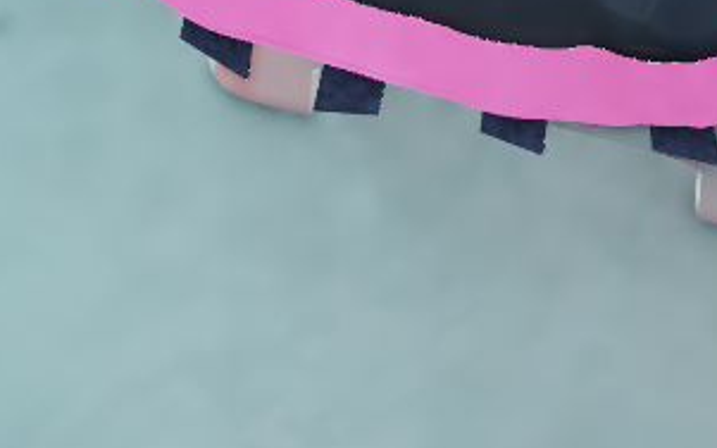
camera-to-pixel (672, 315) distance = 247 cm
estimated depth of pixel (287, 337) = 248 cm
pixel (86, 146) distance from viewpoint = 250 cm
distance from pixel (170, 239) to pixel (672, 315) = 30 cm
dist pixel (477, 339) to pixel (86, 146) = 26 cm
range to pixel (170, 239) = 249 cm
